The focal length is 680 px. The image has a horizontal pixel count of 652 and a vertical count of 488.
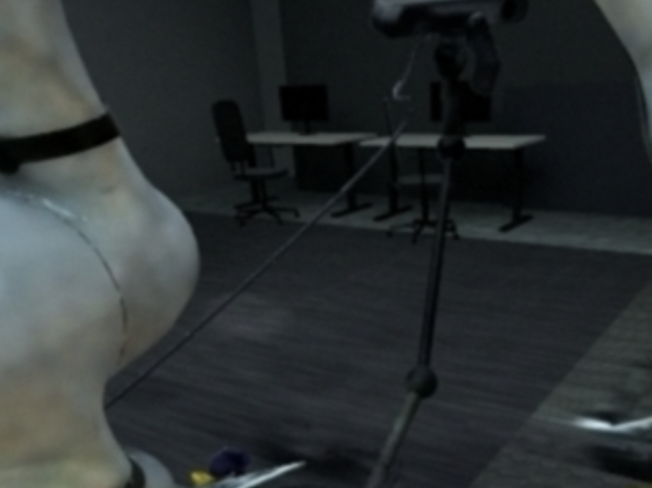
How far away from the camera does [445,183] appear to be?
0.744 m

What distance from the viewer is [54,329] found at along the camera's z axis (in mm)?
299

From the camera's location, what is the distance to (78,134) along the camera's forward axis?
0.346 metres

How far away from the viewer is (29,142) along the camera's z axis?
346 mm
